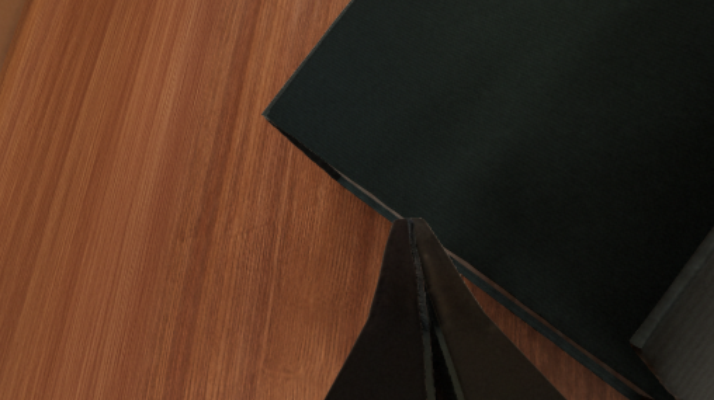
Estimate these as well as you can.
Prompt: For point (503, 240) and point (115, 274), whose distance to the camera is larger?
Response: point (115, 274)

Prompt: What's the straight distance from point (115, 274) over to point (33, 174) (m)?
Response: 0.118 m

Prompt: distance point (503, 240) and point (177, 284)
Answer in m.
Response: 0.207 m

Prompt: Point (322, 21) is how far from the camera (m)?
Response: 0.314 m

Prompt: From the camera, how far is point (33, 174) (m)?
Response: 0.363 m

